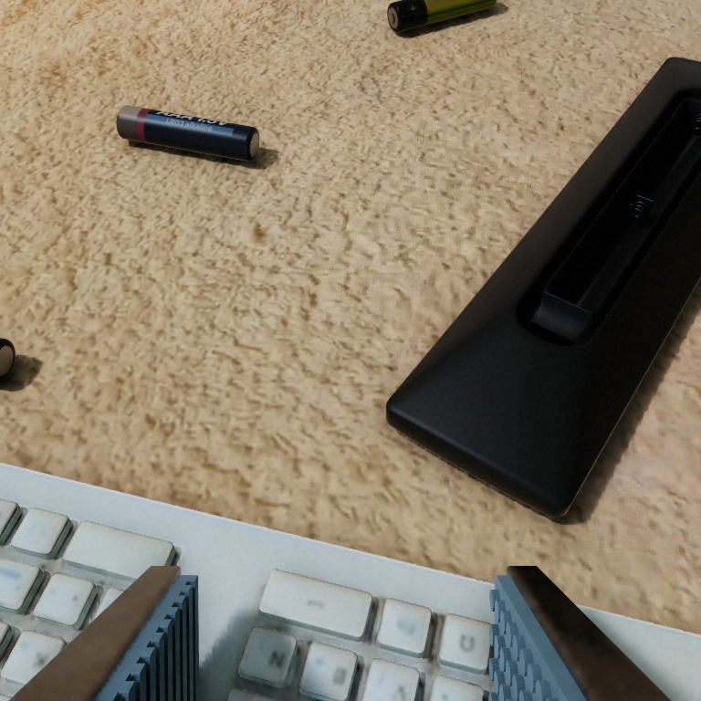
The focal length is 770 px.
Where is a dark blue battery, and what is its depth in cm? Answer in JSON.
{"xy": [143, 120], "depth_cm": 23.4}
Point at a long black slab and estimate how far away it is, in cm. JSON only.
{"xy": [591, 342], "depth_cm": 16.9}
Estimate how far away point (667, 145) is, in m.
0.23
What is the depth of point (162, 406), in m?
0.18
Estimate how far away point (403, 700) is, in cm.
12.1
